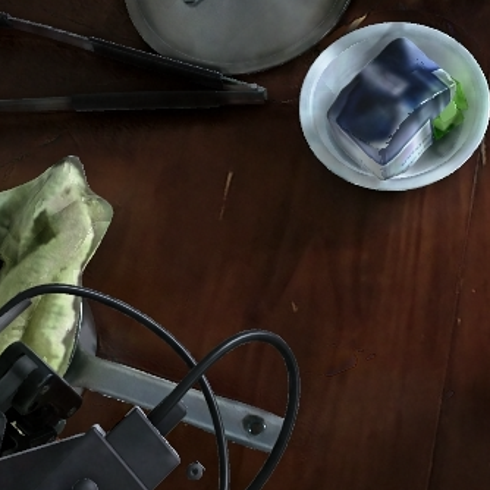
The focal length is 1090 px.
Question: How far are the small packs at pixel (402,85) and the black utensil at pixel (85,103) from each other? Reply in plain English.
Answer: About 9.9 inches apart.

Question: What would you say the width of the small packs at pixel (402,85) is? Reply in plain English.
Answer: Somewhere near 3.5 inches.

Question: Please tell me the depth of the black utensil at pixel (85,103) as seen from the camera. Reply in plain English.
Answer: It's 33.1 inches away.

